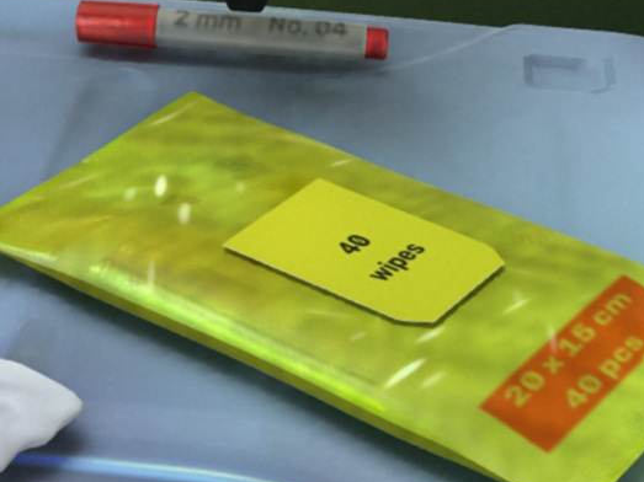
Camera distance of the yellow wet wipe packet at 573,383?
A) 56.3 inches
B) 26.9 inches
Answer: B
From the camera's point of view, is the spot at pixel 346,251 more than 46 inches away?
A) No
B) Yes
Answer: A
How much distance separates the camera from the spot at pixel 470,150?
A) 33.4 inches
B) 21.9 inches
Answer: A
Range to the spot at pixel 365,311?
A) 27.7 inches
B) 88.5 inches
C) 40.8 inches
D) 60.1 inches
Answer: A
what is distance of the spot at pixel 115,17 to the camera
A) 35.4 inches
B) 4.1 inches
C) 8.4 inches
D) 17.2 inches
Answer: A
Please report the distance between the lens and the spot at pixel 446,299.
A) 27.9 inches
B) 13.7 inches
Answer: A
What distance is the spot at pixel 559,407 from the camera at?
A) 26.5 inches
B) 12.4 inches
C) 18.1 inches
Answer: A
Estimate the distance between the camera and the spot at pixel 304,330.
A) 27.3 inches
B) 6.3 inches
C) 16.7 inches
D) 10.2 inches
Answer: A
